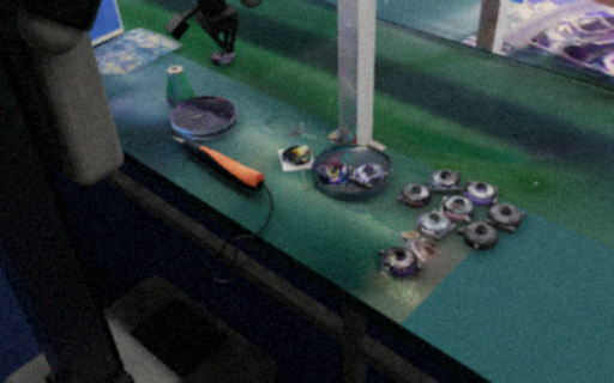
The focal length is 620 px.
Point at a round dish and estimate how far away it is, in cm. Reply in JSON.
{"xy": [208, 126], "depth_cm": 120.3}
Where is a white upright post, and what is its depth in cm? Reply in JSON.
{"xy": [357, 22], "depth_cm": 98.3}
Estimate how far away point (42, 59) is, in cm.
88.7
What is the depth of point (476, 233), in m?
0.930
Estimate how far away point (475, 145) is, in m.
1.139
